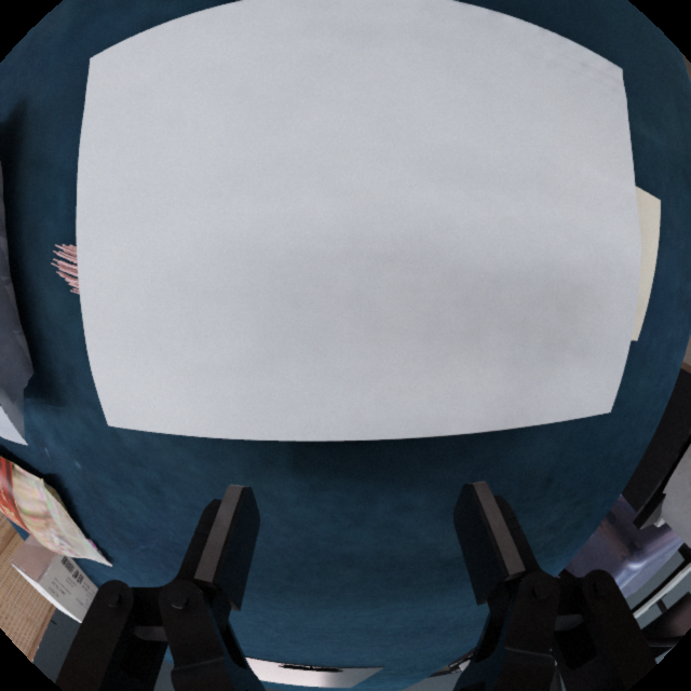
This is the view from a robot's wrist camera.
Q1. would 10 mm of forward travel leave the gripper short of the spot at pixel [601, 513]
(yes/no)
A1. yes

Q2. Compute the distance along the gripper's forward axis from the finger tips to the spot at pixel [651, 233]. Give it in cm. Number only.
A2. 2.8

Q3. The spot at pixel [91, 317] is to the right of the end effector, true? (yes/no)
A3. no

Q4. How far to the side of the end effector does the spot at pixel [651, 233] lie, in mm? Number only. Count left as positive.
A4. -130

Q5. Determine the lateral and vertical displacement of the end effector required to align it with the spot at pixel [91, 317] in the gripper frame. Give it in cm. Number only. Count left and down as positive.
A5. 9.5, -6.2

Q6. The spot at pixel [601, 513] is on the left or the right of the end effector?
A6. right

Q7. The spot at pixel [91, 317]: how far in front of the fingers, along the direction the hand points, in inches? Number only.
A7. 0.6

